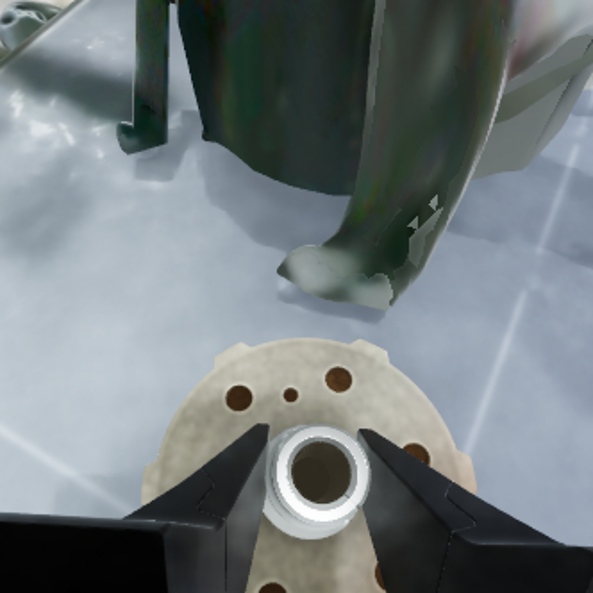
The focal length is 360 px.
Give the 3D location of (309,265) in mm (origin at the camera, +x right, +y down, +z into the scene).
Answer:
(4, -9, 174)

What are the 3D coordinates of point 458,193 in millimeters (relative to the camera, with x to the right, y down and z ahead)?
(61, -35, 159)

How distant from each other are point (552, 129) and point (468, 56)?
11.6 centimetres

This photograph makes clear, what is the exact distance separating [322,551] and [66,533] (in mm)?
88

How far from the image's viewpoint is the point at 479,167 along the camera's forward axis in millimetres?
195

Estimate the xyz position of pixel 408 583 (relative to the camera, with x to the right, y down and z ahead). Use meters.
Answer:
(0.021, 0.057, 0.061)

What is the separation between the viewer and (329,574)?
9.0 cm

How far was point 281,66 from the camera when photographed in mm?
140

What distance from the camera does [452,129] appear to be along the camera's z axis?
137 millimetres

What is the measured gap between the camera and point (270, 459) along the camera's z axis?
87 mm

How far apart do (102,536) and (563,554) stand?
46 mm

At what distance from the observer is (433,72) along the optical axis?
127 mm

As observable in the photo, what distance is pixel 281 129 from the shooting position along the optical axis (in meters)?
0.16

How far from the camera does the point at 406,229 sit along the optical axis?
0.541 feet

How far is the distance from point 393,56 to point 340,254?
0.07m

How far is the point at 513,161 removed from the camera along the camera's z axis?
207mm
